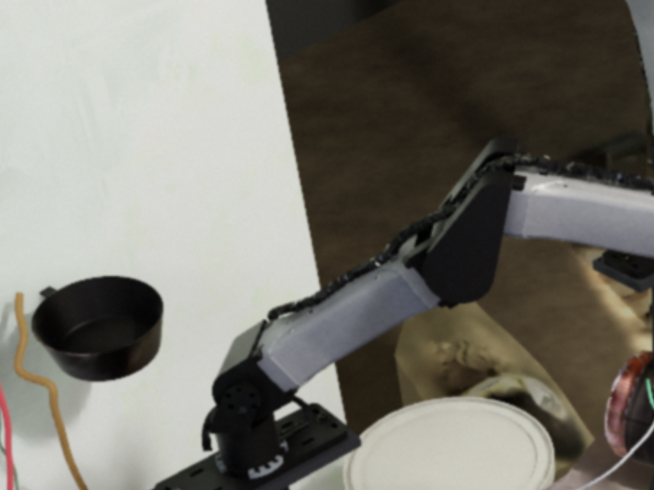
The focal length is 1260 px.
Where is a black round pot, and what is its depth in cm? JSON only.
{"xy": [84, 344], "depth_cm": 143.8}
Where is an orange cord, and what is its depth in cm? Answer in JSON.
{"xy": [62, 435], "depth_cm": 142.1}
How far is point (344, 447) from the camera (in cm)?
131.7
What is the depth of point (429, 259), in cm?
108.3
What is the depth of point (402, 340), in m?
2.310
